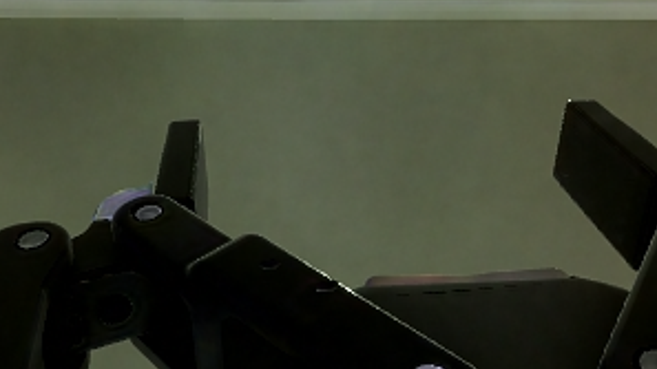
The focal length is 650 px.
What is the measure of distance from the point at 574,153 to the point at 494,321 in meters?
0.08

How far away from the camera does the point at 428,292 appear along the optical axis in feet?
0.32

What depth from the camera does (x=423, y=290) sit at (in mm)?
99

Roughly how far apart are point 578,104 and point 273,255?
3.78 inches

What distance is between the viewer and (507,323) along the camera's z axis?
94mm

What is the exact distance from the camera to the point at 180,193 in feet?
0.40

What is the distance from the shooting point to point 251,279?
0.290 feet

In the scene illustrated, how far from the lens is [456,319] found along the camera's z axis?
0.09 m

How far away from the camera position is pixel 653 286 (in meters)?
0.09

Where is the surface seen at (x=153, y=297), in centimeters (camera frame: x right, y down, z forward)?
(-3.0, 1.9, 11.1)

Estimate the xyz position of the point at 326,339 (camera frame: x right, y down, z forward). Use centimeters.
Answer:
(-0.1, 1.8, 8.0)

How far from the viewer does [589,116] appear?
15.2 cm

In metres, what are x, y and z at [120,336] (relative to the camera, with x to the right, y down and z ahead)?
(-0.036, 0.026, 0.112)

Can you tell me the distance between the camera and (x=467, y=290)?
0.10 meters
